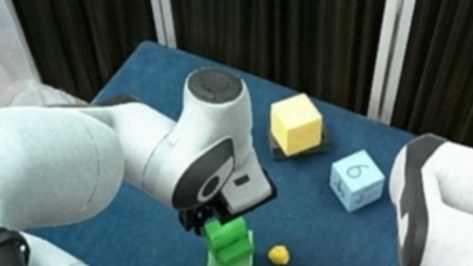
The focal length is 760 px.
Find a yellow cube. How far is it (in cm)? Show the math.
Position in the image: (289, 116)
Edges: (287, 99), (305, 148)
Size in the image = sqrt((305 - 287)^2 + (148 - 99)^2) = 52 px
Actual size ≈ 10.3 cm
Depth = focal length * actual size / size in the image = 760 * 10.3 / 52 = 150.5 cm
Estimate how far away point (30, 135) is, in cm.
62.7
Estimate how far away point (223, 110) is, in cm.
92.5
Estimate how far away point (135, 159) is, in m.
0.924
